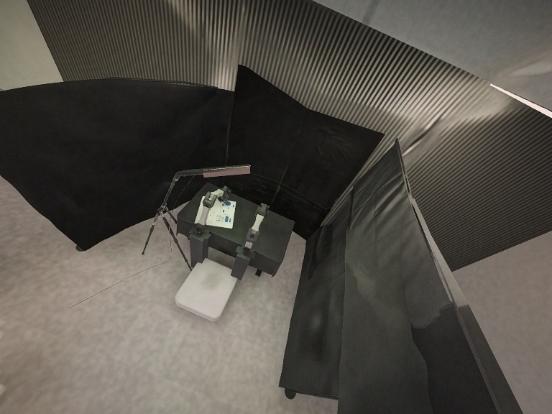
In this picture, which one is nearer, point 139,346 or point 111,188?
point 139,346

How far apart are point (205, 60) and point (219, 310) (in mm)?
2602

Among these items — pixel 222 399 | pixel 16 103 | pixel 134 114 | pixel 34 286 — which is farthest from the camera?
pixel 34 286

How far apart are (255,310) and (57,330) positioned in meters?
1.83

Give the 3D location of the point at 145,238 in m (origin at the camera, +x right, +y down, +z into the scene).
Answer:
(-1.673, 0.410, 2.494)

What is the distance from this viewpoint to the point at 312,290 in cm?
226.4

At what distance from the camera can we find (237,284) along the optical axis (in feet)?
8.09

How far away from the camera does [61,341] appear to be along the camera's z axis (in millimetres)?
1720

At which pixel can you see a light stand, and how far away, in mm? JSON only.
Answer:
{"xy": [214, 172], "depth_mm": 1518}

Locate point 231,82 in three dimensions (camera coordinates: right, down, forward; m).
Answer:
(-0.474, -1.338, 2.086)

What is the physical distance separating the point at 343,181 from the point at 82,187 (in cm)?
264.4

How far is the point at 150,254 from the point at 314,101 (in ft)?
8.49

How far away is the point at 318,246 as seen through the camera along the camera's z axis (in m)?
2.74

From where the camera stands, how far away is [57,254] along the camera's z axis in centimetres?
211.6

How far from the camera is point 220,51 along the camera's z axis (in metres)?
1.92

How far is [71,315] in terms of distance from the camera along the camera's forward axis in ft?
6.06

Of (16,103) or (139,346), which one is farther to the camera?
(139,346)

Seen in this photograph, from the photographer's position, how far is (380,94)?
1.81m
